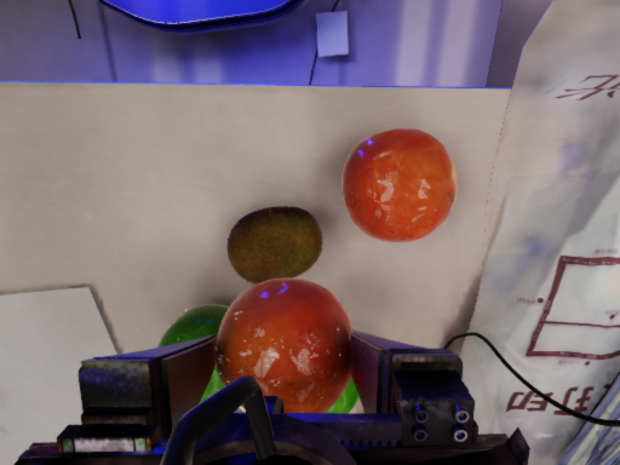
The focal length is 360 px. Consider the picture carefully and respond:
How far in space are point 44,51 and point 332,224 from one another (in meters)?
1.035

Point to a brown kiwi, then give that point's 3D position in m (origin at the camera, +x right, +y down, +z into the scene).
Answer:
(282, 231), at (-0.019, 0.000, 0.246)

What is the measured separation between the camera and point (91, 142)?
27.0cm

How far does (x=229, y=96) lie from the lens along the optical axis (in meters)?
0.257

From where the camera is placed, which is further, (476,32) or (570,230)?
(476,32)

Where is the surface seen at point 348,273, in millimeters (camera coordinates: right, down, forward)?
(34, 36, 316)

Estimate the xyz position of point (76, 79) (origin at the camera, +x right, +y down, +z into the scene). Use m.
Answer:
(-0.612, -0.402, 0.938)

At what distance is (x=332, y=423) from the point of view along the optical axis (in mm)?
118

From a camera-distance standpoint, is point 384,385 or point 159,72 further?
point 159,72

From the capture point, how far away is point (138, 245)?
0.305 metres

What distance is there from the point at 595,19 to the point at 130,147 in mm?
334

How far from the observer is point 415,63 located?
923 mm

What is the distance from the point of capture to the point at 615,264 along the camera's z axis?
0.882 ft

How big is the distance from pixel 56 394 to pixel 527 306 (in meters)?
0.460

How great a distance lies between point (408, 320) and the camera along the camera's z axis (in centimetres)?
33.6

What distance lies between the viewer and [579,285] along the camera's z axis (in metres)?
0.279

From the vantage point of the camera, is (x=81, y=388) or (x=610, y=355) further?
(x=610, y=355)

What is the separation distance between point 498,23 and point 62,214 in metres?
1.026

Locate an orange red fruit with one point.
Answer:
[399,185]
